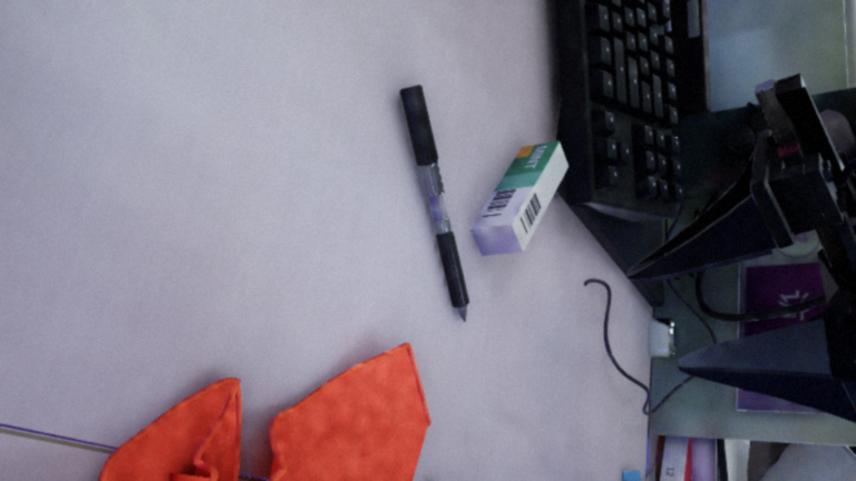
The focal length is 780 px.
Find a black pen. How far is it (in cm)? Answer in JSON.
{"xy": [429, 170], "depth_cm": 39.9}
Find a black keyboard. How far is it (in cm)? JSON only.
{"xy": [596, 51], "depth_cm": 53.0}
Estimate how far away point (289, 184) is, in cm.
32.6
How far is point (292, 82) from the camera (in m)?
0.33
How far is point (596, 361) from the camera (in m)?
0.58
